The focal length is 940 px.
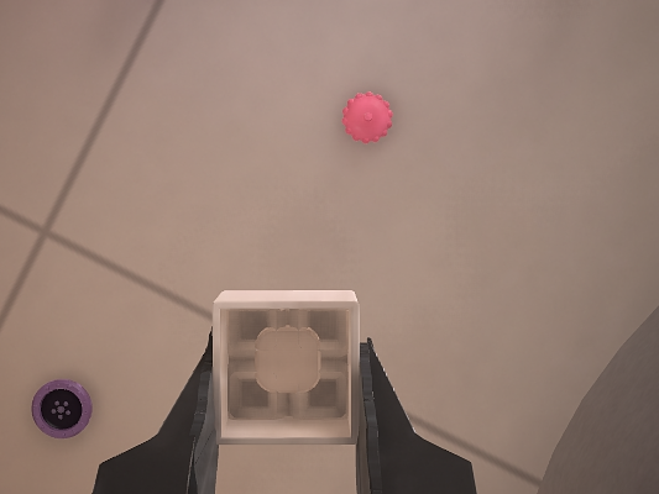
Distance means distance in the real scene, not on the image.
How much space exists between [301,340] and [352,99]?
359 millimetres

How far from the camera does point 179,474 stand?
4.39 inches

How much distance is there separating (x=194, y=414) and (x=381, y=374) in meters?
0.027

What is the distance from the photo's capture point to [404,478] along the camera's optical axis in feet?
0.363

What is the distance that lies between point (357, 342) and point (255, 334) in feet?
0.064

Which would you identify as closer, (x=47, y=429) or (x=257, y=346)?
(x=257, y=346)

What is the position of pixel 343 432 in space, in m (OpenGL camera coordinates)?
(0.002, -0.027, -0.137)

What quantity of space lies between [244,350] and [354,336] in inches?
0.76

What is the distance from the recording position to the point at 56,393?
1.631 ft

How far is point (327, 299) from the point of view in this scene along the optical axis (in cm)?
13.5

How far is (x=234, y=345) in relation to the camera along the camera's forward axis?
144 mm

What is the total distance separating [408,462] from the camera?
0.113 meters

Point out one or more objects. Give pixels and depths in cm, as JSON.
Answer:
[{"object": "pink round toy", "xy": [372, 115], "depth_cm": 48.6}, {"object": "white square block", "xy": [262, 356], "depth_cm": 14.3}]

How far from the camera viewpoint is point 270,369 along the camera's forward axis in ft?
0.471

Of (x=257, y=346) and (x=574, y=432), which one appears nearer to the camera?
(x=257, y=346)

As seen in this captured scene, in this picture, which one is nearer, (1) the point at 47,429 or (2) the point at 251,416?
(2) the point at 251,416

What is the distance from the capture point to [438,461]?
113 mm

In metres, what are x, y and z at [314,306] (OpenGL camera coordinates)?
(-0.002, -0.009, -0.133)
